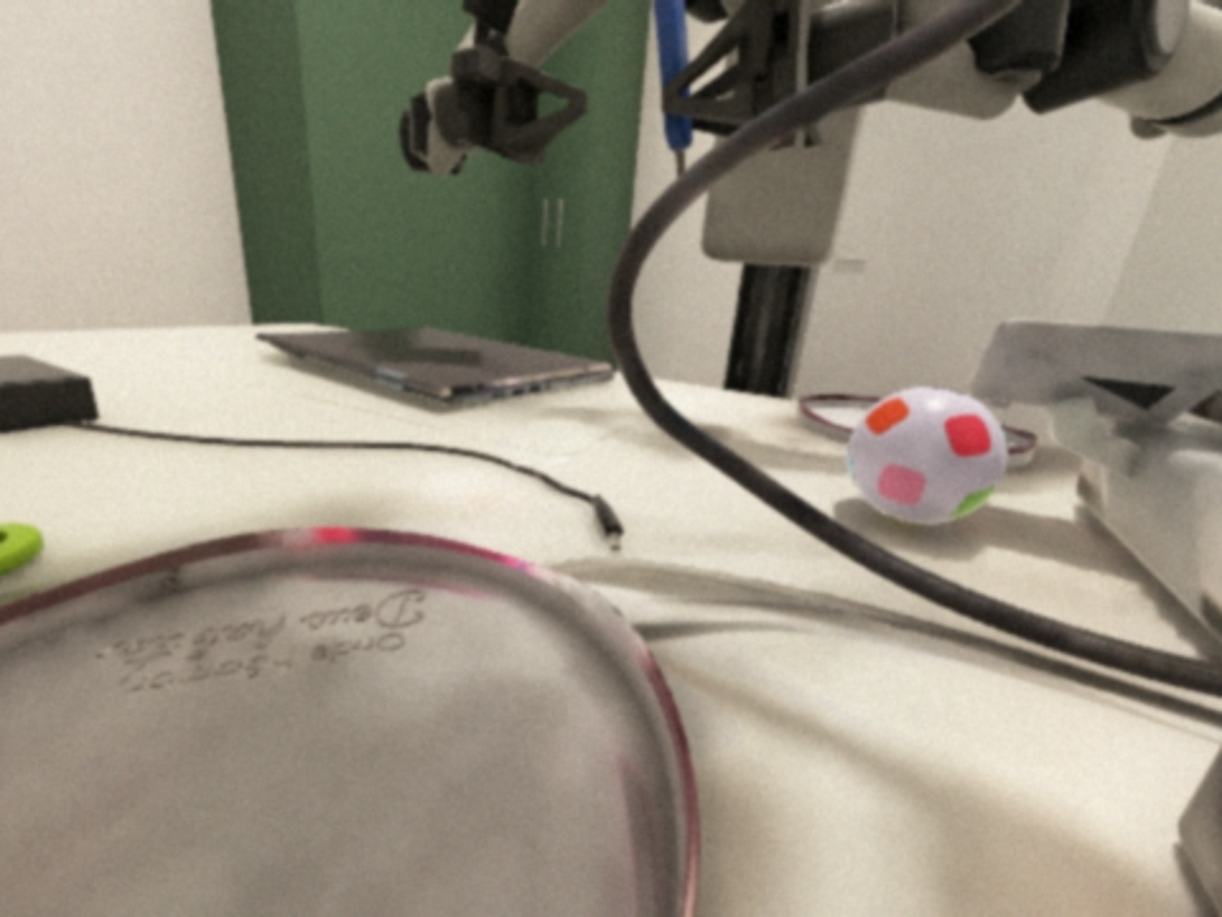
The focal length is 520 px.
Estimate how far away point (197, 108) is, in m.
1.55
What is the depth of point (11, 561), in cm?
16.7
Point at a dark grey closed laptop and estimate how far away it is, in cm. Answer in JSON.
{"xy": [464, 378], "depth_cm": 43.5}
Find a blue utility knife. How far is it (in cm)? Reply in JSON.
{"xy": [670, 57], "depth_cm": 36.9}
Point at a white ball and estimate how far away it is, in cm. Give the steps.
Pixel: (894, 454)
Opposite edges: (927, 387), (927, 524)
Apparent span = 524 - 387 = 137 px
Physical span ≈ 6.5 cm
Distance = focal length × physical span / apparent span = 520 × 6.5 / 137 = 24.7 cm
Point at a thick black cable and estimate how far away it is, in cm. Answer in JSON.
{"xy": [1108, 653], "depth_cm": 15.4}
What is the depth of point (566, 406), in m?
0.46
